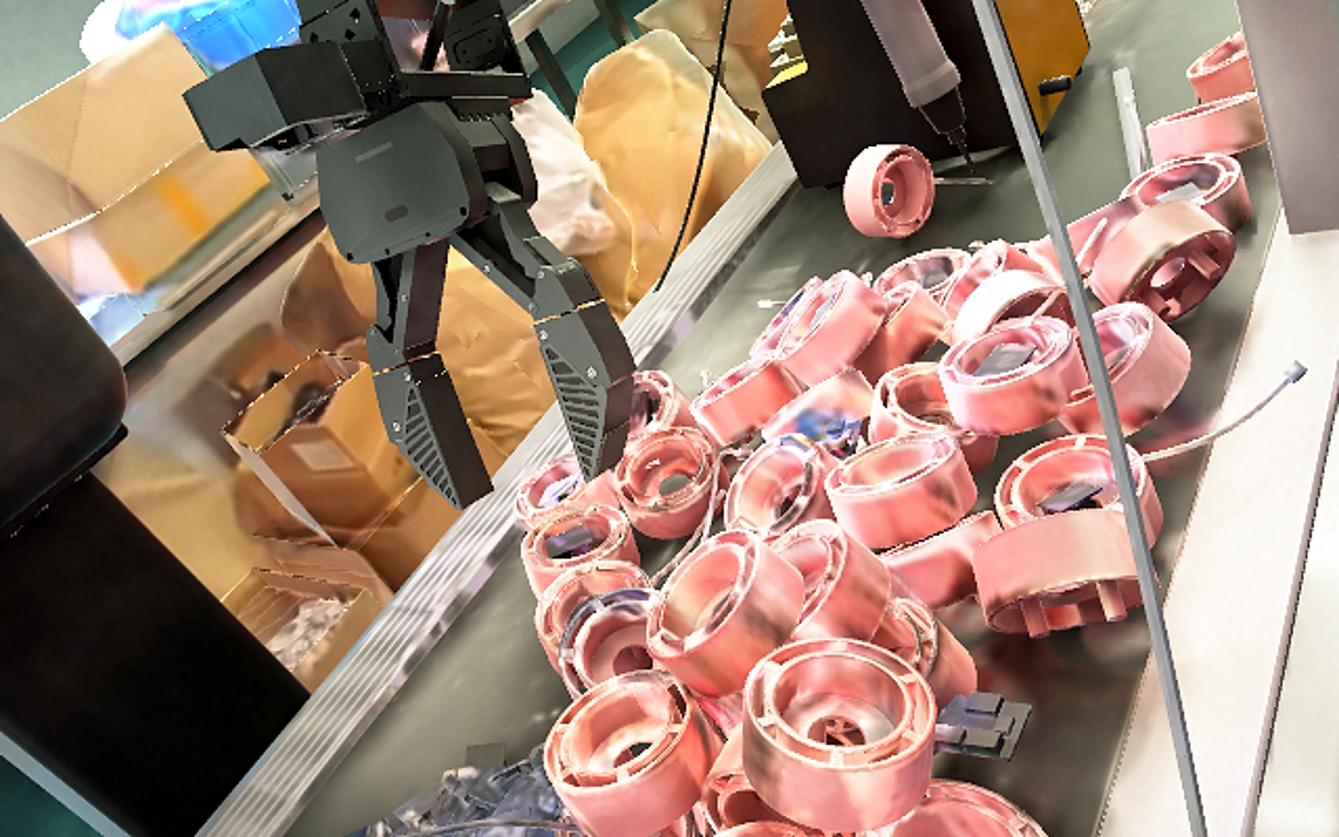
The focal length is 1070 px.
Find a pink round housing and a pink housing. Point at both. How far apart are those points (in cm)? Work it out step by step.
Pink round housing: pixel (860, 679), depth ≈ 32.8 cm
Pink housing: pixel (576, 762), depth ≈ 36.7 cm
Gap across the image ≈ 9.9 cm
Depth gap = 36.7 - 32.8 = 3.9 cm
Distance = sqrt(gap across the image^2 + depth gap^2) = sqrt(9.9^2 + 3.9^2) = 10.6 cm
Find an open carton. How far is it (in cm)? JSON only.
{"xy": [354, 471], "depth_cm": 182.6}
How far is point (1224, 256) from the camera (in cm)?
46.9
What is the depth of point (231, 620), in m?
0.780
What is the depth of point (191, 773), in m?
0.752
